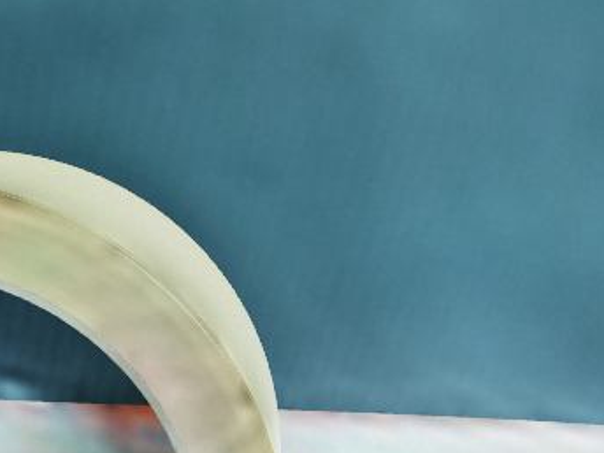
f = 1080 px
<question>what depth is the surface at 545,409 at</question>
<answer>189 millimeters</answer>
<question>Hey, which is nearer the camera, the surface at 503,339 or the surface at 195,434?</question>
<answer>the surface at 195,434</answer>
<question>Work out whether the surface at 132,257 or the surface at 320,357 is the more distant one.</question>
<answer>the surface at 320,357</answer>
<question>If you measured straight from the surface at 503,339 to the surface at 251,41 with a ruler, what would you get?</question>
<answer>66 millimeters</answer>
<question>What distance separates the surface at 257,211 from the surface at 545,409?</question>
<answer>60 millimeters</answer>
<question>Looking at this photo, what's the depth of the surface at 251,41?</question>
<answer>177 millimeters</answer>
<question>What's the range from the camera to the surface at 257,211?</question>
<answer>181 millimeters</answer>
<question>Find the distance between the surface at 320,357 and the surface at 195,434.</question>
<answer>48 millimeters</answer>
